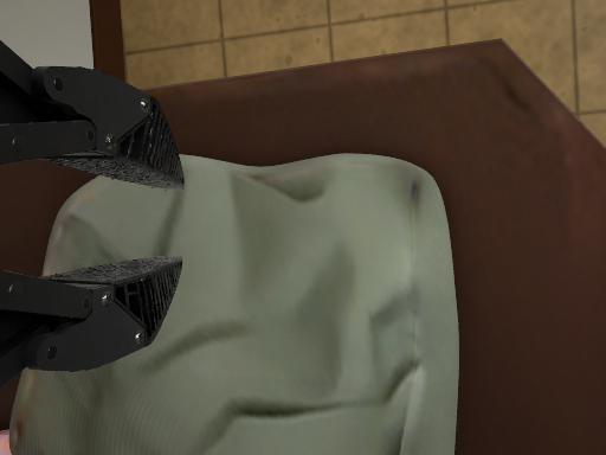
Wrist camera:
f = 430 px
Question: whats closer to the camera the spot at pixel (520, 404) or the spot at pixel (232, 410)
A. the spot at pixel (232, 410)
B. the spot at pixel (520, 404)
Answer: A

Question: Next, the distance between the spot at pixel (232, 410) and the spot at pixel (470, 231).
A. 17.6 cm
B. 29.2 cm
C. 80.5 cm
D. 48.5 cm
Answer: A

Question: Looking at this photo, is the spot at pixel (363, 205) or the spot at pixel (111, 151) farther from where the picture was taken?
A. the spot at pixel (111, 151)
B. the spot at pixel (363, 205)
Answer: B

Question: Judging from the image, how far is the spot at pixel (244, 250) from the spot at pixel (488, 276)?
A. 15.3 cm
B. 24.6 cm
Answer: A

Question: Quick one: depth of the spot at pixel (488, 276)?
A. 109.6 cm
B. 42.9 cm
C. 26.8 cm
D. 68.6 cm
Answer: C

